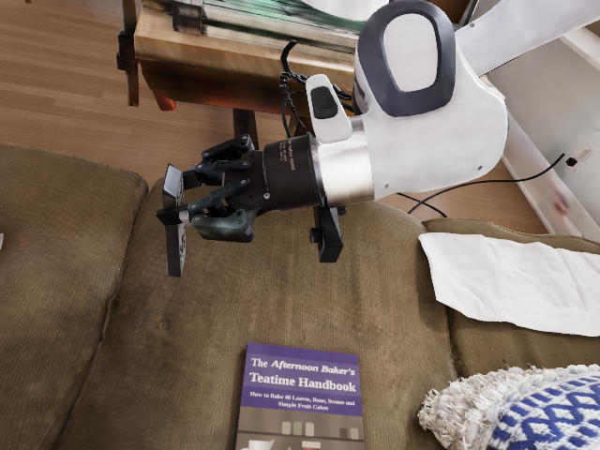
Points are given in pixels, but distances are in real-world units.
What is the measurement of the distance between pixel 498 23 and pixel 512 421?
0.45m

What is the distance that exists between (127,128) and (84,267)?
1140mm

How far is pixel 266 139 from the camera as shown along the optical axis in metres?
1.67

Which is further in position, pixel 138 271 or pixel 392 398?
pixel 138 271

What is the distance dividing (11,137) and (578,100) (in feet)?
7.54

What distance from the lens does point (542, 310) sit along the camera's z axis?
2.166ft

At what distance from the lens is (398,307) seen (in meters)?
0.61

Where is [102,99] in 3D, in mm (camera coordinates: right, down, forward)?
(-836, -530, 1589)

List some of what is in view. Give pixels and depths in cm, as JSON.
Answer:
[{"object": "black remote", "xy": [176, 267], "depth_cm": 49.6}, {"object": "white cloth", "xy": [558, 290], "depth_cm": 69.0}]

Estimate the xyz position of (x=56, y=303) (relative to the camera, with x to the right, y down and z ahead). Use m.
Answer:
(-0.312, 0.100, 0.480)

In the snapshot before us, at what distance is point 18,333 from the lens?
445 mm

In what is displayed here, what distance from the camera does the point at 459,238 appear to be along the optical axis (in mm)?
730

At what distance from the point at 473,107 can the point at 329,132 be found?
13.0cm

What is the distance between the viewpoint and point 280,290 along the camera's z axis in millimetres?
573

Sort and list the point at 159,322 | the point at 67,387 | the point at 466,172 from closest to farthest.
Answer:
the point at 466,172, the point at 67,387, the point at 159,322

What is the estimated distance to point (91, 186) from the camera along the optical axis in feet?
2.02

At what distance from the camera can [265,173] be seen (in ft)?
1.20

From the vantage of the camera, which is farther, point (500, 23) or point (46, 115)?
point (46, 115)
